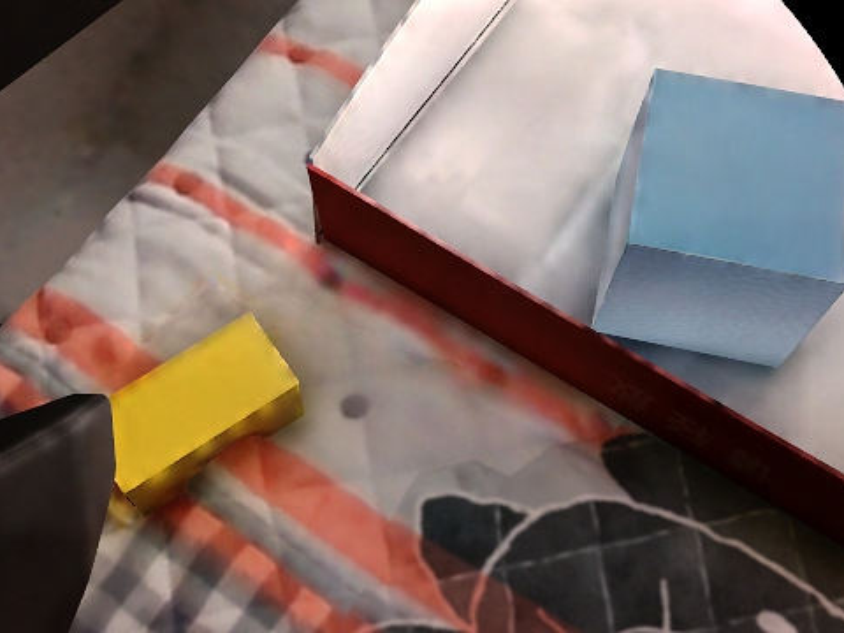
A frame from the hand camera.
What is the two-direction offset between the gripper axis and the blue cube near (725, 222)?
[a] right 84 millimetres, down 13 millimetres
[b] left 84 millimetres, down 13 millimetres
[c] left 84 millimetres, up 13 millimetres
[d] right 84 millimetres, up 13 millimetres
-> [a]
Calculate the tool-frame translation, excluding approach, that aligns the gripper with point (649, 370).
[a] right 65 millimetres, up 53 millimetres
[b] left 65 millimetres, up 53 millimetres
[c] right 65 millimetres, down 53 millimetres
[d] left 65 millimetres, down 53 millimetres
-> [c]
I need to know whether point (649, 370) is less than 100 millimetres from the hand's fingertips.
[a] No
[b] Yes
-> [a]
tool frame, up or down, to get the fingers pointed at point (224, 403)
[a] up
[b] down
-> [b]
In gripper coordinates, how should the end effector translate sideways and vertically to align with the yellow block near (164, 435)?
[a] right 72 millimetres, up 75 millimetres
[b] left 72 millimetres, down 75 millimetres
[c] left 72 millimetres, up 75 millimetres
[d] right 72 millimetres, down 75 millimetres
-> [b]
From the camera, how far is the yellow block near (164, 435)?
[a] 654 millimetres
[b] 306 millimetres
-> [b]
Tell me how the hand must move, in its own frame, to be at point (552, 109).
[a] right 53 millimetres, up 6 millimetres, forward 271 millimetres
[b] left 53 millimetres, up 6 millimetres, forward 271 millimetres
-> [a]
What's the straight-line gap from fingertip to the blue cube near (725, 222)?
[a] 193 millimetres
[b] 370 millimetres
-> [a]
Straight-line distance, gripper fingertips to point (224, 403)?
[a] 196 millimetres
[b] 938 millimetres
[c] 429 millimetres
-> [a]
